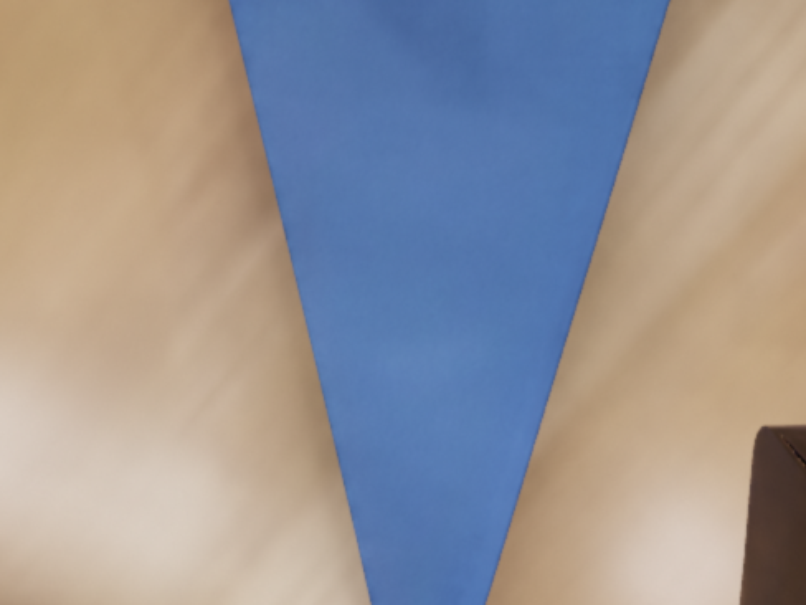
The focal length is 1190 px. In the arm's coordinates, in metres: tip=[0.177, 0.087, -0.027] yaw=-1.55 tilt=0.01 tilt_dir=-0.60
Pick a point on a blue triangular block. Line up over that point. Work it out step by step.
Blue triangular block: pixel (478, 91)
Spot straight below the gripper: (320, 311)
Gap right in the picture ≈ 0.023 m
Gap up in the picture ≈ 0.032 m
Picture right, in the arm's axes = (cos(yaw), sin(yaw)) = (cos(-1.55), sin(-1.55)) = (0.021, -1.000)
Picture up, in the arm's axes = (-sin(yaw), cos(yaw)) = (1.000, 0.021)
Move = gap right × picture right + gap up × picture up = 0.023 × (0.021, -1.000) + 0.032 × (1.000, 0.021) = (0.032, -0.022) m
Goal = tip + move = (0.177, 0.087) + (0.032, -0.022) = (0.209, 0.065) m
Distance to move = √(0.032² + (-0.022)²) = 0.039 m
Lined up before moving (within 0.02 m)? 0.039 ≥ 0.02, so no
